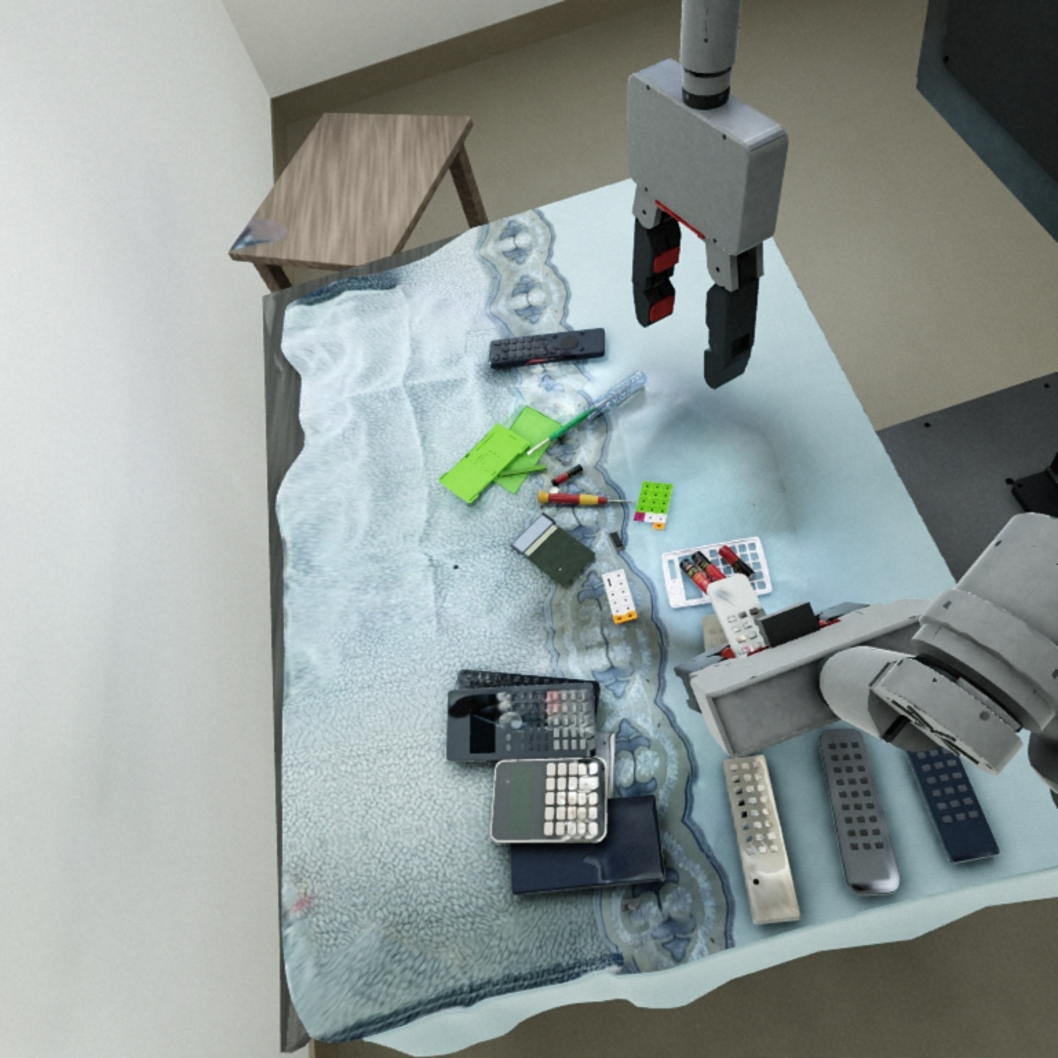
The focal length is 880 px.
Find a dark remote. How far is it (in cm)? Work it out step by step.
Pixel: (869, 831)
Endpoints: (835, 728), (876, 895)
Span in the image = √((876 - 835)² + (895 - 728)²) = 172 px
Real span ≈ 15.4 cm
Distance = focal length · real span / span in the image = 880 · 15.4 / 172 = 78.8 cm
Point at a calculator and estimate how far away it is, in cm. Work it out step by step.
Pixel: (524, 817)
Endpoints: (493, 800), (607, 800)
Span in the image = 607 - 493 = 114 px
Real span ≈ 11.8 cm
Distance = focal length · real span / span in the image = 880 · 11.8 / 114 = 91.1 cm
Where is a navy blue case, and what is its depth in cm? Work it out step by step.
Pixel: (628, 854)
Endpoints: (511, 852), (661, 837)
Span in the image = √((661 - 511)² + (852 - 837)²) = 151 px
Real span ≈ 14.9 cm
Distance = focal length · real span / span in the image = 880 · 14.9 / 151 = 86.8 cm
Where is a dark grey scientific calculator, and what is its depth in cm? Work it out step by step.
Pixel: (521, 718)
Endpoints: (446, 724), (595, 720)
Span in the image = √((595 - 446)² + (724 - 720)²) = 149 px
Real span ≈ 16.1 cm
Distance = focal length · real span / span in the image = 880 · 16.1 / 149 = 95.1 cm
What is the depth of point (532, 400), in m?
1.192
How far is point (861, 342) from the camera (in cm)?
204.3
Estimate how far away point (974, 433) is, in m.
1.392
